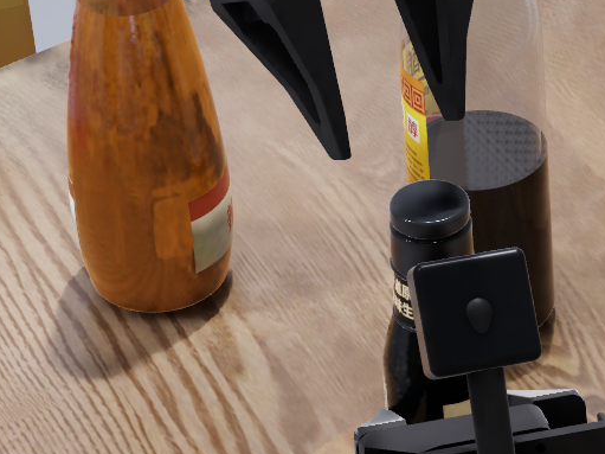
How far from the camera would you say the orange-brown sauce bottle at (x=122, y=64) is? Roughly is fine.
Close to 6 feet.

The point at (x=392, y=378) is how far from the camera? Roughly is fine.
5 feet from the camera.

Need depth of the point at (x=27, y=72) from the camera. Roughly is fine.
It's roughly 6 feet from the lens.

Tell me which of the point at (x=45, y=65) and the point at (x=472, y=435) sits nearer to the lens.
It's the point at (x=472, y=435).

